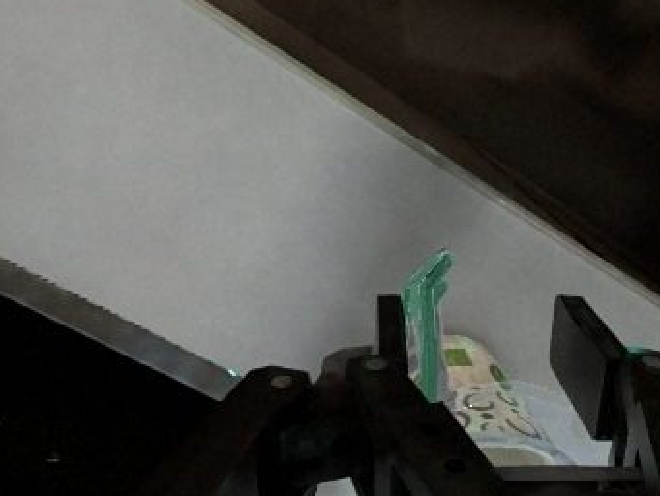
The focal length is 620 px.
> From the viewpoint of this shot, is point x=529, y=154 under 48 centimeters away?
No.
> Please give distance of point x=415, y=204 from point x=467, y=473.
About 22.5 centimeters.
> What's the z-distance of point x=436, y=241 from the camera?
About 30.9 centimeters.
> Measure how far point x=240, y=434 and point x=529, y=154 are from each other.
About 113.2 centimeters.
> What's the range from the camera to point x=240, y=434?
About 10.5 centimeters.
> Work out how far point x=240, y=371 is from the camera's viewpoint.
About 33.6 centimeters.
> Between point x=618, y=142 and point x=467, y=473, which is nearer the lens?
Point x=467, y=473.
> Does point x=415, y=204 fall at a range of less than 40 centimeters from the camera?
Yes.
